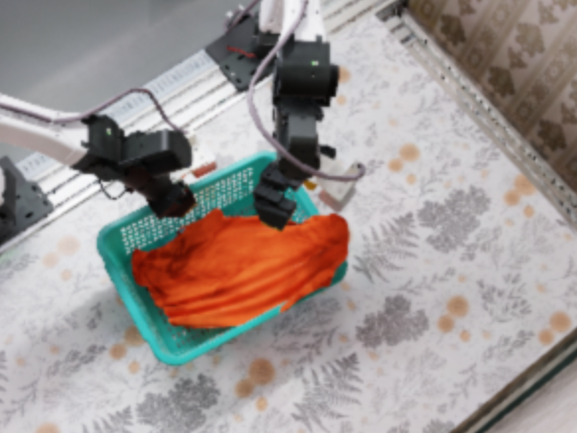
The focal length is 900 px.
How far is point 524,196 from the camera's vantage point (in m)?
1.69

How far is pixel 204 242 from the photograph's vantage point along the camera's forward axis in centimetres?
150.3

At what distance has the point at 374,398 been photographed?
1.50m

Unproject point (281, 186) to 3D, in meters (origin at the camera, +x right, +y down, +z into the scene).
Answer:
(-0.011, -0.042, 1.302)

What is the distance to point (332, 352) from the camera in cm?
151.8

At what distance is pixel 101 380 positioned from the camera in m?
1.45

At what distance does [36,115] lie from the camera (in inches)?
47.14

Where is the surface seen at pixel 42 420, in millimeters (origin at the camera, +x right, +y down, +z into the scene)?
(-398, 329, 1408)

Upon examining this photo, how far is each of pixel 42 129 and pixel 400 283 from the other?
0.69m

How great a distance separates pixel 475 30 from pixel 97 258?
0.82 metres

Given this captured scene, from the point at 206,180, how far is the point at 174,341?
273 mm

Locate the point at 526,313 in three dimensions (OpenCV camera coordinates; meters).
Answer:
(0.414, 0.171, 1.593)

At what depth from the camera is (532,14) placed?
160.1 centimetres

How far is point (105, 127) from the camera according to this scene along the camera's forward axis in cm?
128.2

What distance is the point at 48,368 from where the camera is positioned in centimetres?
144.3
